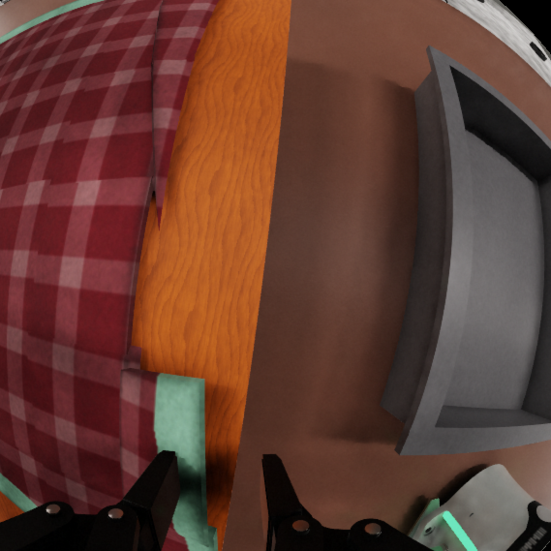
**If I want the fingers aimed exactly at the tub at (460, 352), how do I shift them without going forward?**
right 222 mm and up 23 mm

**Horizontally speaking, is the shirt dress at (40, 195) right of the tool tip?**
no

**camera view, up or down, to get the fingers pointed at the spot at pixel (9, 175)**
up

**What's the offset between my fingertips and the spot at pixel (503, 305), per axis of my own frame?**
right 298 mm, up 68 mm and forward 103 mm

**What forward advance puts the fingertips level with the shirt dress at (40, 195)?**
9 mm

**how far to the spot at pixel (402, 442) from the fingertips**
124 mm

